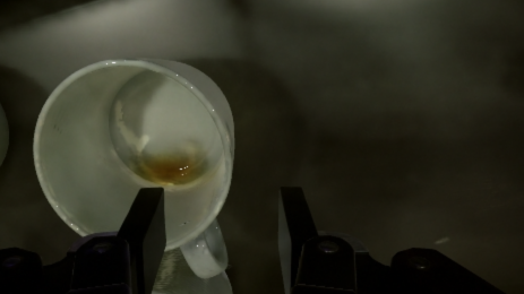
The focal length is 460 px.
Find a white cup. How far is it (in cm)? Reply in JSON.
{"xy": [118, 107], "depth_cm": 26.4}
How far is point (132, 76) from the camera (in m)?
0.258
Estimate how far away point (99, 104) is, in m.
0.250
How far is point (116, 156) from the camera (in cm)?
26.9
